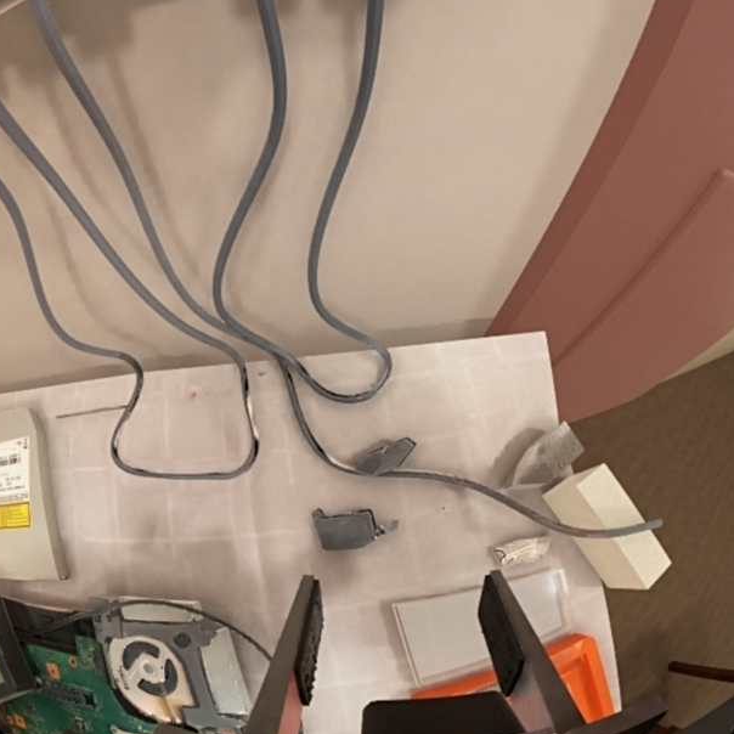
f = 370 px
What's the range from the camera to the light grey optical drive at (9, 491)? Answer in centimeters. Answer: Maybe 16.9 cm.
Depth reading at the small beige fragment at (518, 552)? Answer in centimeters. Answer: 19.1 cm, roughly.
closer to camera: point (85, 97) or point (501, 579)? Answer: Looks like point (85, 97).
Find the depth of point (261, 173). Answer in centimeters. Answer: About 12.6 cm from the camera.
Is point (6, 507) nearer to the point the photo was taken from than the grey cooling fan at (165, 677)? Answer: Nope
